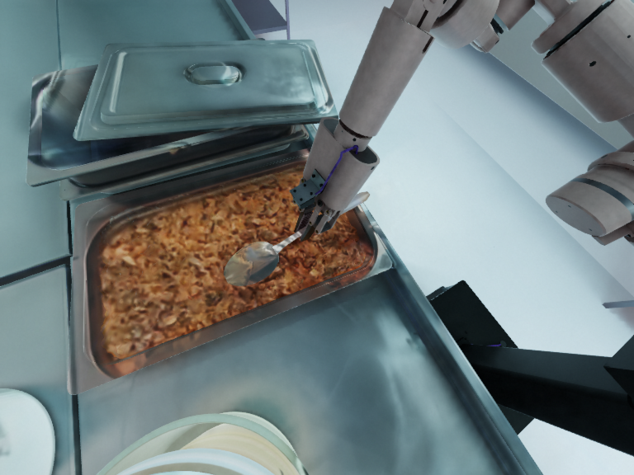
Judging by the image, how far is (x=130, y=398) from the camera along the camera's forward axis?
1.123 ft

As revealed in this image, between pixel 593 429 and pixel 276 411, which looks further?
pixel 593 429

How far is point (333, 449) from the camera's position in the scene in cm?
33.3

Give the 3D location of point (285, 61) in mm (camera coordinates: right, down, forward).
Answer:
(-77, -426, 507)

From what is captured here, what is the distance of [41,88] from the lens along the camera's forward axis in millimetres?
446

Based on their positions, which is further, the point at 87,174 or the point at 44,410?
the point at 87,174

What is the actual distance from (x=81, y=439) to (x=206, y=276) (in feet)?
0.949

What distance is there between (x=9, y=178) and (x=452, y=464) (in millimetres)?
1070

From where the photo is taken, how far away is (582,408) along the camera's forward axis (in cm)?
47.3

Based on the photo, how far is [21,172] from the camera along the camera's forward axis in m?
0.497

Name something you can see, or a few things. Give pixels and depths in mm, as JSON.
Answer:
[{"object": "steel pan cover", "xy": [285, 95], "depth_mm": 457}, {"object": "steel serving spoon", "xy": [266, 261], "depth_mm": 385}, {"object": "steel tray", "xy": [68, 190], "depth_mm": 418}]

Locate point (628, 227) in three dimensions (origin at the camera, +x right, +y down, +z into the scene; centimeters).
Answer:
(43.6, -1.4, 29.4)

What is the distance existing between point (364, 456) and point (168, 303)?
0.407 metres

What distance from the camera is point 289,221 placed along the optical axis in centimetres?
44.5

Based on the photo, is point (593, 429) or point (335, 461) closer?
point (335, 461)

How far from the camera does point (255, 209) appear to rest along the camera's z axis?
45.1 centimetres

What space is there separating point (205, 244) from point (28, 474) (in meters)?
0.365

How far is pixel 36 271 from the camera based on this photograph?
432 mm
